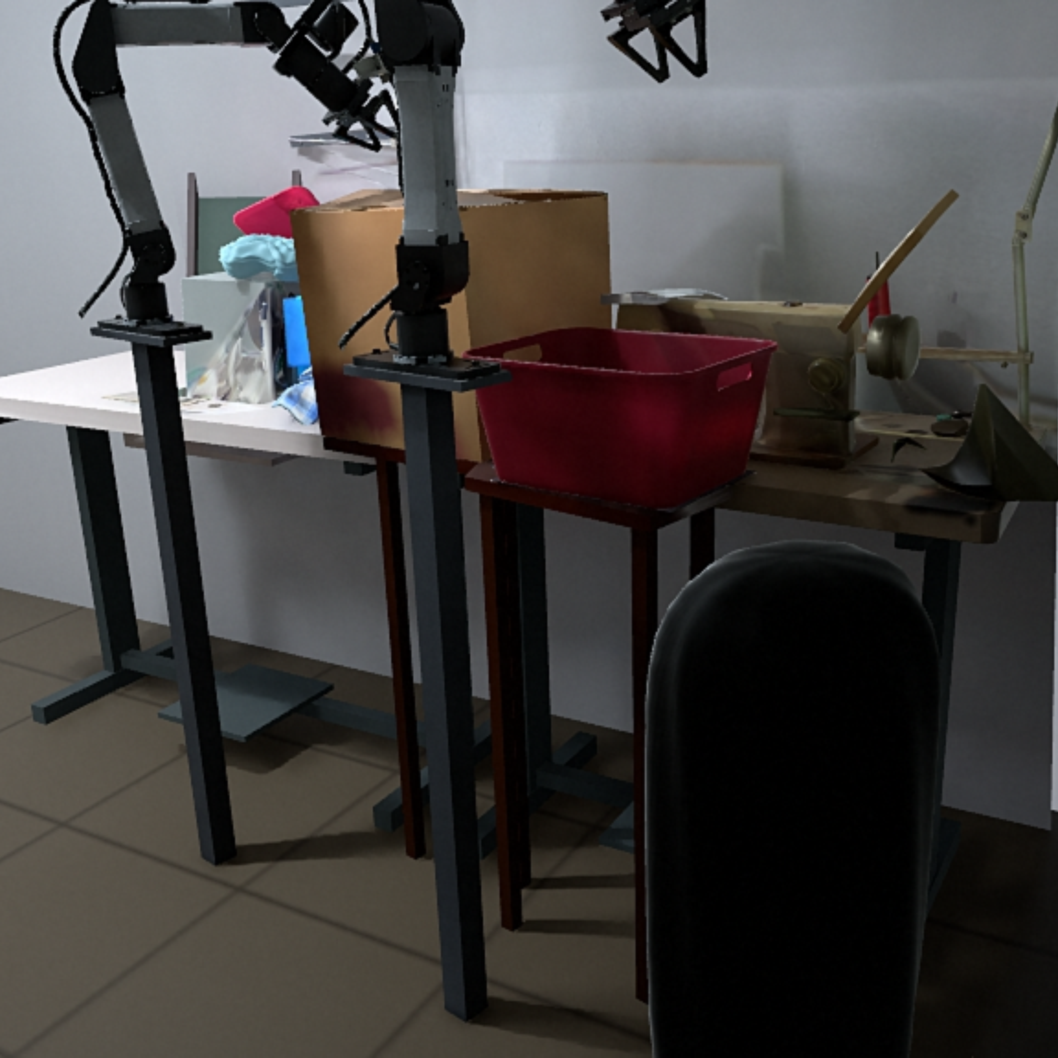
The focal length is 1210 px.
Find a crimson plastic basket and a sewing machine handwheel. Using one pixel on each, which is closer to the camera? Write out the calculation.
Crimson plastic basket: at (651, 430), depth ~ 146.3 cm
Sewing machine handwheel: at (897, 344), depth ~ 162.3 cm
Depths: 146.3 < 162.3
Answer: crimson plastic basket
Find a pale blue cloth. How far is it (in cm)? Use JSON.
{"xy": [245, 261], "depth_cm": 220.1}
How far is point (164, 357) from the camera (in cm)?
186.6
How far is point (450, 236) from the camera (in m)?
1.399
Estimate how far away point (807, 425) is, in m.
1.725
